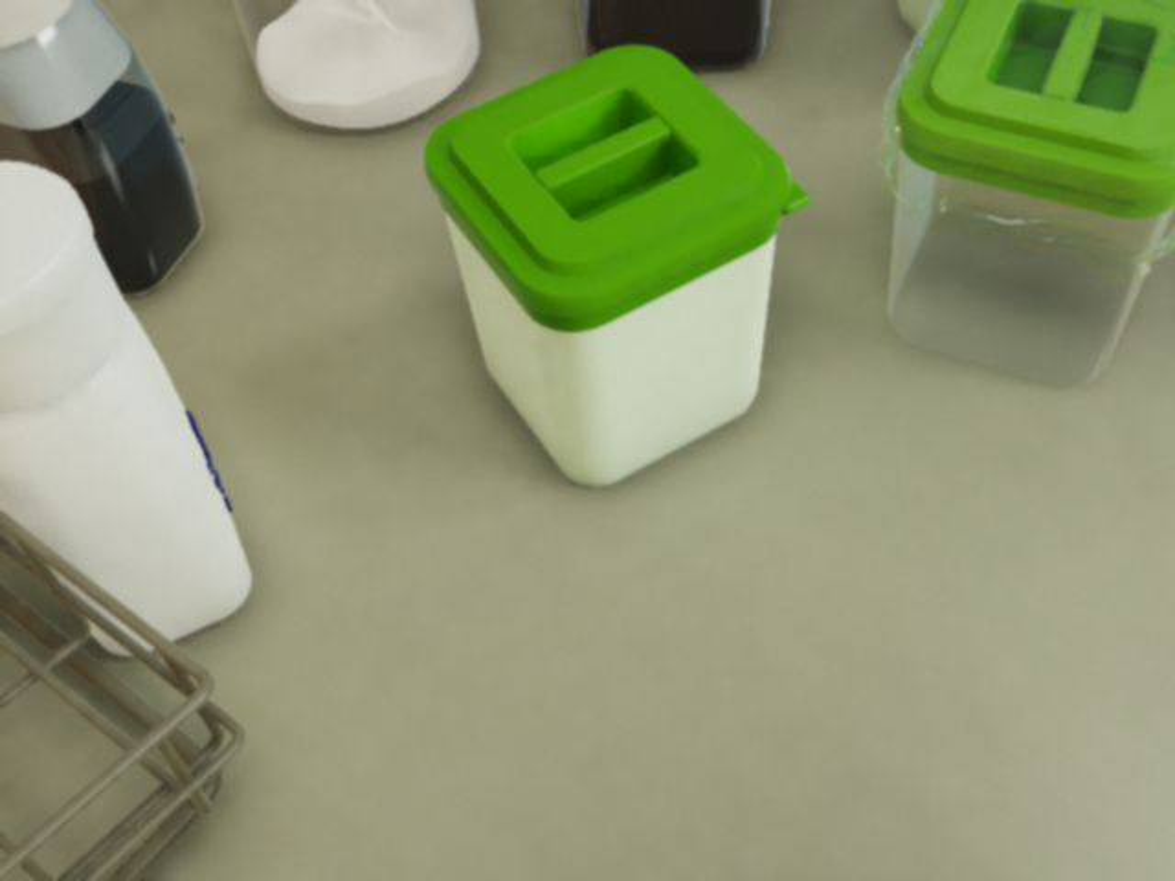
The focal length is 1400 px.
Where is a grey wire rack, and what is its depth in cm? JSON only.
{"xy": [166, 731], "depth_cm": 25.3}
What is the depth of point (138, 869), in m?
0.315
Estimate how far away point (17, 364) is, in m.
0.275
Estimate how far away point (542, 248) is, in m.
0.311
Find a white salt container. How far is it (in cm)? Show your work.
Pixel: (628, 401)
Endpoints: (481, 346), (759, 364)
Apparent size = sqrt((759 - 481)^2 + (364 - 346)^2) = 279 px
Actual size: about 7.5 cm
Distance = focal length * actual size / apparent size = 1400 * 7.5 / 279 = 37.6 cm
